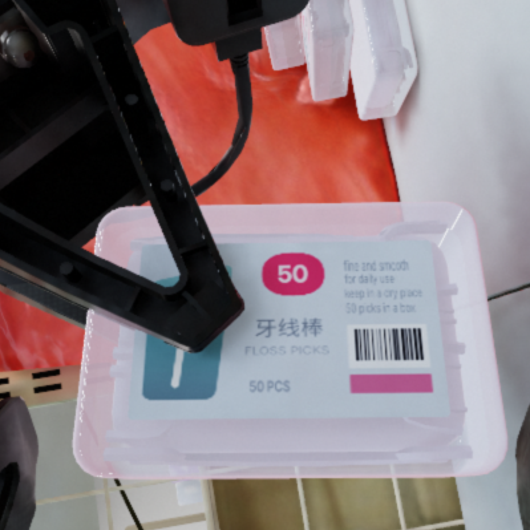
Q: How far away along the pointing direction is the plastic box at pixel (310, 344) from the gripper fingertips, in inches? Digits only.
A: 0.4
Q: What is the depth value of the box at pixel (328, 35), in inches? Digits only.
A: 12.3
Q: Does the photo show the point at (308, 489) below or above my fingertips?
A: below
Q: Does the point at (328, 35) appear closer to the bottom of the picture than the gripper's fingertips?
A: no
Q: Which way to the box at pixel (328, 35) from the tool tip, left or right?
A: right
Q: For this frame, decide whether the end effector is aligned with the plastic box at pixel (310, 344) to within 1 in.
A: yes
